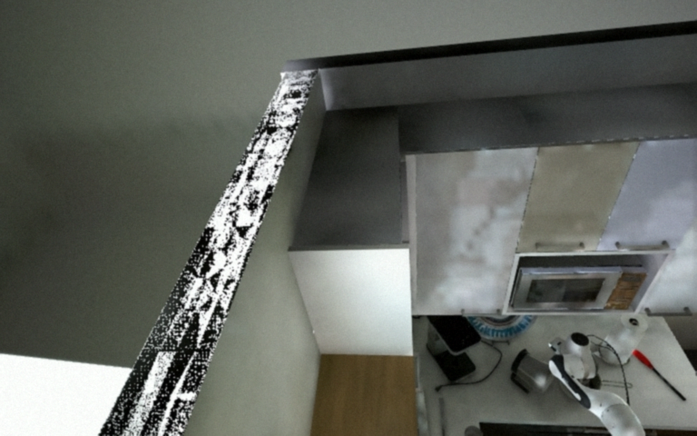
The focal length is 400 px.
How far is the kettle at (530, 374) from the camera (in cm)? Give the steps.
Physical size ≈ 18.6 cm
Edge pixels: (521, 389), (540, 358)
Size in the image = √((540 - 521)² + (389 - 358)²) = 36 px
Distance from the camera = focal length × physical size / size in the image = 400 × 18.6 / 36 = 206.7 cm
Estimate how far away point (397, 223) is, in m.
1.089
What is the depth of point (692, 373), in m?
2.045
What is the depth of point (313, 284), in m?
1.149
